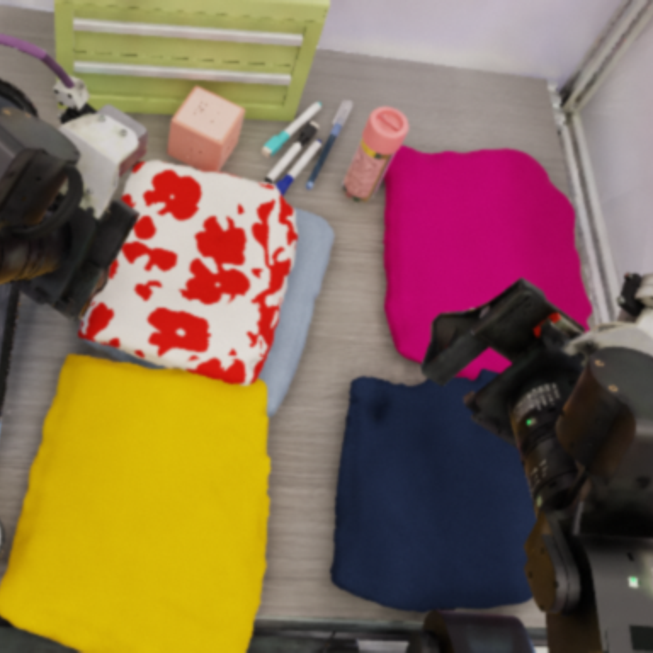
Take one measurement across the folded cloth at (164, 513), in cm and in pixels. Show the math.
Physical span ≈ 21.8 cm
Edge pixels: (25, 496), (266, 527)
Apparent span = √((266 - 25)² + (527 - 496)²) = 243 px
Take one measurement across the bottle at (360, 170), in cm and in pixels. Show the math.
Physical span ≈ 3.8 cm
Edge pixels: (350, 165), (380, 180)
Apparent span = √((380 - 350)² + (180 - 165)²) = 34 px
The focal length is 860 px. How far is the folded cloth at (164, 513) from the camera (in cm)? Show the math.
Depth = focal length · physical span / apparent span = 860 · 21.8 / 243 = 77.2 cm
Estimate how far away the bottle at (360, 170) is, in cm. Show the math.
Depth = focal length · physical span / apparent span = 860 · 3.8 / 34 = 96.1 cm
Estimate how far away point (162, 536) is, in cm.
75.9
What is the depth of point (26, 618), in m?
0.715
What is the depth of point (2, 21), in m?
1.045
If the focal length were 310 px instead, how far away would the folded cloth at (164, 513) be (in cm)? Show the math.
Depth = focal length · physical span / apparent span = 310 · 21.8 / 243 = 27.8 cm
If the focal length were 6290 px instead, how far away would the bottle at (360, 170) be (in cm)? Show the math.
Depth = focal length · physical span / apparent span = 6290 · 3.8 / 34 = 703.0 cm
